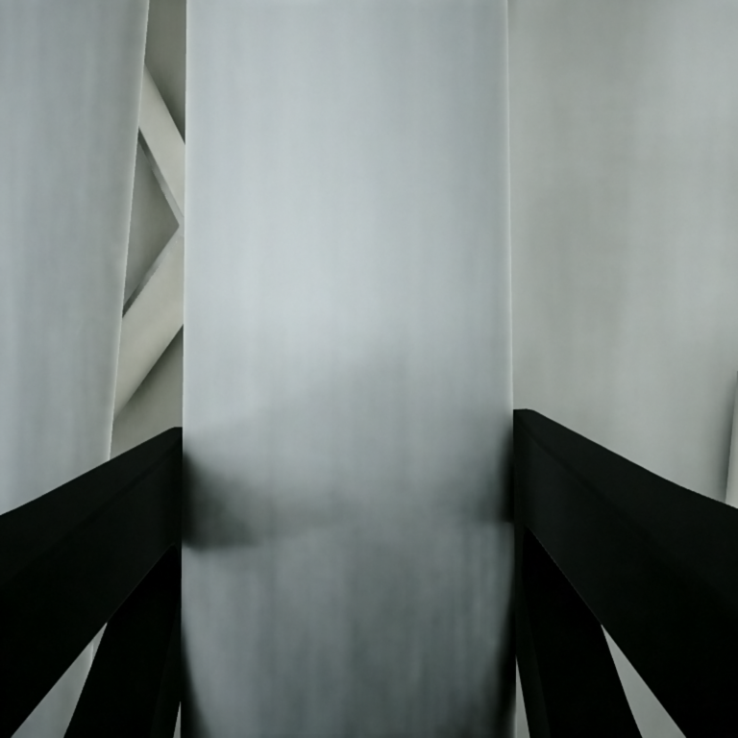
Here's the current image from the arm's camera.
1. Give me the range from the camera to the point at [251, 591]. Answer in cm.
7.9 centimeters
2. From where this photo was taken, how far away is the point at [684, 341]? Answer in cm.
21.3 centimeters
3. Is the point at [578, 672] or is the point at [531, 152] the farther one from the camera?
the point at [531, 152]
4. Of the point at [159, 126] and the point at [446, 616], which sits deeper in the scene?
the point at [159, 126]
